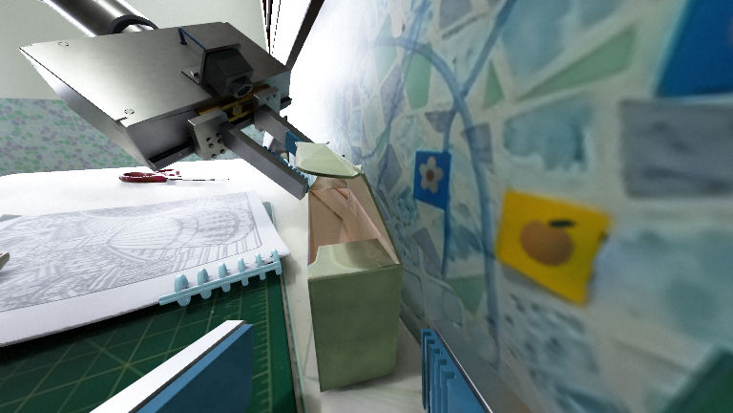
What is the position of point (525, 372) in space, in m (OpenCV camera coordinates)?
(0.046, 0.048, 0.062)

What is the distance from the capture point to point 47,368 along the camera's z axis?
0.276 feet

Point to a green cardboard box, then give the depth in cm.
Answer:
[337, 221], 16.1 cm

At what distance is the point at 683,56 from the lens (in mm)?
33

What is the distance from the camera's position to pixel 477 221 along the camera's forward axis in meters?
0.071

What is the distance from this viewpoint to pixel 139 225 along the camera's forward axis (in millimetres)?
198

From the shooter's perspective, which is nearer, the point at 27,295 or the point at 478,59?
the point at 478,59

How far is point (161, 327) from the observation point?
0.332ft

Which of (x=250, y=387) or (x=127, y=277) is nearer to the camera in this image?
(x=250, y=387)

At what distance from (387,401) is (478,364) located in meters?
0.053

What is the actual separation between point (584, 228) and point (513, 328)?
0.036m

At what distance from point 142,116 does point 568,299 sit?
0.222m

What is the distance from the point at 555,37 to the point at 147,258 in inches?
8.91

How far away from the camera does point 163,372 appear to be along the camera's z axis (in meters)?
0.041

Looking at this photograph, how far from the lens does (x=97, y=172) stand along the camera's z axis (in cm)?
43.6

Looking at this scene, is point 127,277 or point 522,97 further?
point 127,277

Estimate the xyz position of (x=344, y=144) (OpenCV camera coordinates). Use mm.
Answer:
(-19, -53, 186)

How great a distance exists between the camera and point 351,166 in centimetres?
6.4
